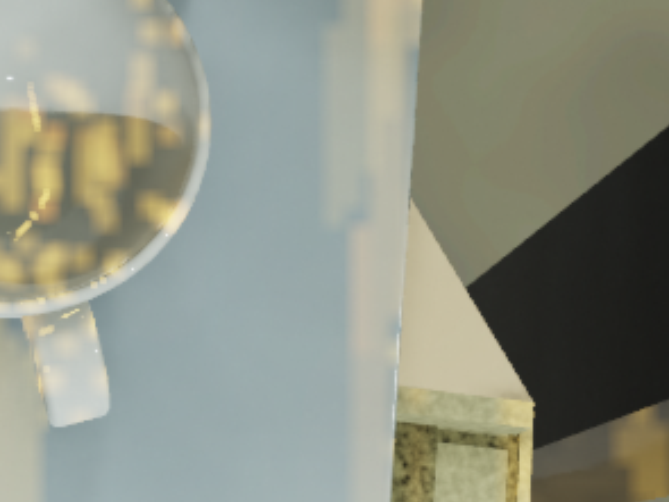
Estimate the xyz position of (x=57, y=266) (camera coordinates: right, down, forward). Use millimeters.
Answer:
(-79, 4, 406)

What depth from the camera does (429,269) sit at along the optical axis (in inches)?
17.88

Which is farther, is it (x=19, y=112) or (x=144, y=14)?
(x=19, y=112)

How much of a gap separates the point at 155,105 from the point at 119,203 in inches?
1.22

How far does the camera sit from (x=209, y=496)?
41.4 cm

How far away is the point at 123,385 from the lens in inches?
16.42

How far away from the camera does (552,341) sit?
0.808m

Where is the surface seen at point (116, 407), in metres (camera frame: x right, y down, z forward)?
(-0.063, 0.046, 0.415)

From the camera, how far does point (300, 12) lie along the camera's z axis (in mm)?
459

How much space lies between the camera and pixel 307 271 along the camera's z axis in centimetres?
43.8

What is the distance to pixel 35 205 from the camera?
1.372ft

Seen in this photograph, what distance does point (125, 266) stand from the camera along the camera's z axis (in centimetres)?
35.9

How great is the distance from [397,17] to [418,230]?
0.226 ft

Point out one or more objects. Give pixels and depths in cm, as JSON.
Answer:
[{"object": "cup", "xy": [69, 71], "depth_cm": 41.8}]

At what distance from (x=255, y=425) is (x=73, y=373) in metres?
0.082

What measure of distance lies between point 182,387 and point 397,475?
0.076 meters
